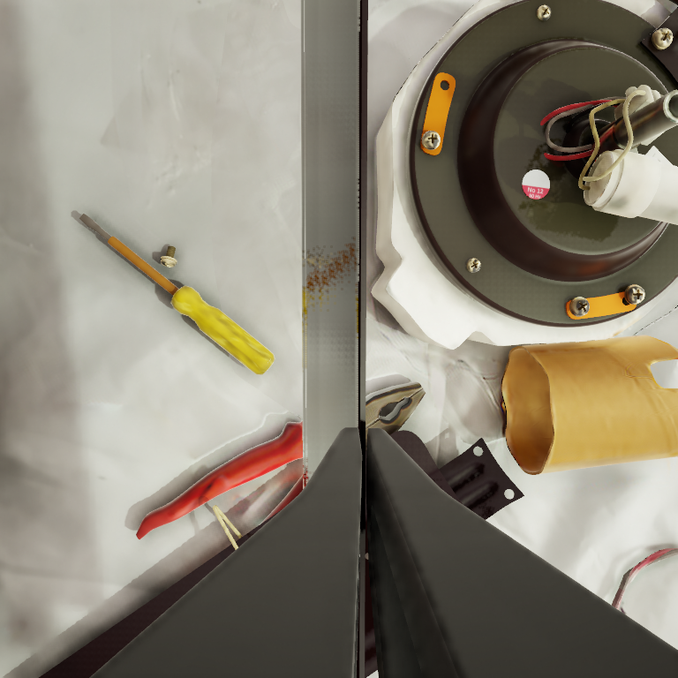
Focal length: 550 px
Q1. So how far away from us is the yellow-handled screwdriver at (186, 305) in this picture, in millimetres?
A1. 336

Q2. Need depth of the red-handled pliers at (257, 455) from the camera. Report lengths in millimetres.
A2. 347

Q3. Does the reddish wire at (671, 553) lie beyond 600mm of the camera? Write 1 for yes and 0 for no.
A3. 0

Q4. What's the distance from my viewpoint to the surface at (538, 244), in millimetres?
A4. 294

